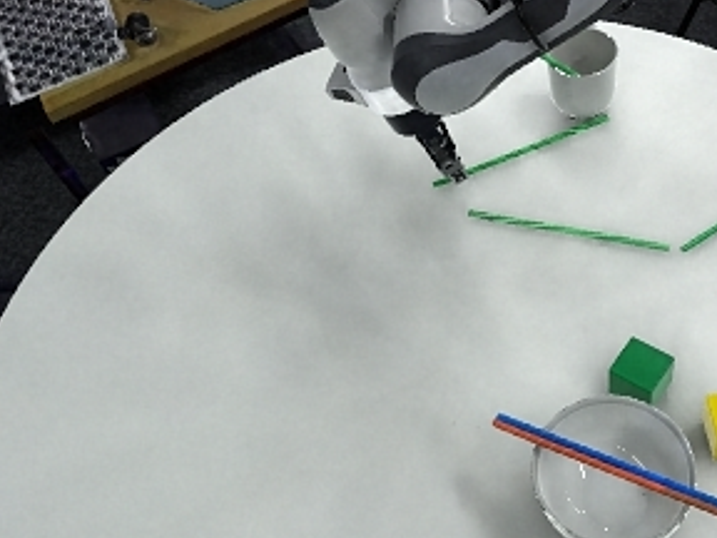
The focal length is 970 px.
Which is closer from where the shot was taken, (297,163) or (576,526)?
(576,526)

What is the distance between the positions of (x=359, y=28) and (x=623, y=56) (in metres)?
0.512

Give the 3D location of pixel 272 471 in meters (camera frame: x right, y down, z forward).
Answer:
(-0.094, 0.222, 1.075)

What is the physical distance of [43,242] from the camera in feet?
7.796

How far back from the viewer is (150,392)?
45.99 inches

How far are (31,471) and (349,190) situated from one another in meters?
0.520

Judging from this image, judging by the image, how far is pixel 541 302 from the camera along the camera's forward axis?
112.8 centimetres

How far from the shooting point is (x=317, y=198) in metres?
1.293

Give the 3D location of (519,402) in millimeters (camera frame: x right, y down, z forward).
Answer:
(176, 146, 1061)

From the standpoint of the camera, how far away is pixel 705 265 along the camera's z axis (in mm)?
1111

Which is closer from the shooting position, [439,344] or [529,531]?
[529,531]

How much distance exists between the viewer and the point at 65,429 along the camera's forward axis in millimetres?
1162

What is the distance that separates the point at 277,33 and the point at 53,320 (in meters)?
1.580

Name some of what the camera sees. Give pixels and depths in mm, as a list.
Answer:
- green cube [648, 372]: 996 mm

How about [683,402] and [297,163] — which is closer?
[683,402]

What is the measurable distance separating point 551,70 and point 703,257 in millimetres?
303

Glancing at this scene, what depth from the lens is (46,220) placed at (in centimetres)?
241.9

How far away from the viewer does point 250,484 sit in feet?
3.516
